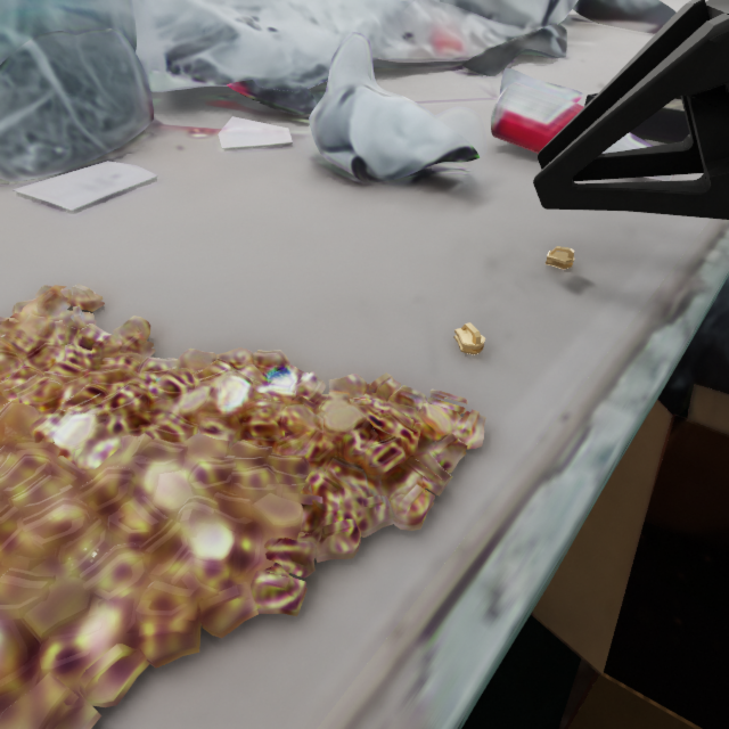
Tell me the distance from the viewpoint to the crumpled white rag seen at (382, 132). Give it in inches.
12.2 inches.
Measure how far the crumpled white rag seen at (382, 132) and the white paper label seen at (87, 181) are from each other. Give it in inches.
They're about 7.3 inches apart.
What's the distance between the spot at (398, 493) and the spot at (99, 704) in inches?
Around 3.1 inches.
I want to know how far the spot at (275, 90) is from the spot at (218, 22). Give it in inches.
They're about 2.7 inches apart.
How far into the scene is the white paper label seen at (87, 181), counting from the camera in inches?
Estimated at 12.6 inches.
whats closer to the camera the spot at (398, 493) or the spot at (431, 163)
The spot at (398, 493) is closer.
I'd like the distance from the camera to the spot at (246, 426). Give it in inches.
Close to 5.9 inches.
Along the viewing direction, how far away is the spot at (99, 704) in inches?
I'd say 4.1 inches.
